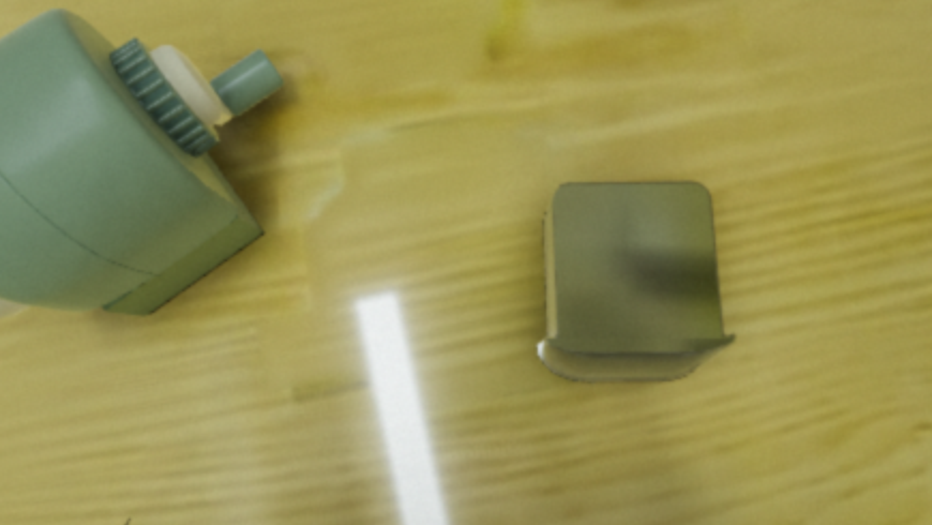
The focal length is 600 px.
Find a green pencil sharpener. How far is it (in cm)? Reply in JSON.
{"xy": [108, 221], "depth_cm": 14.6}
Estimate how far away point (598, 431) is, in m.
0.19
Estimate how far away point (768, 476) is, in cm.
18.9
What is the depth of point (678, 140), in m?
0.21
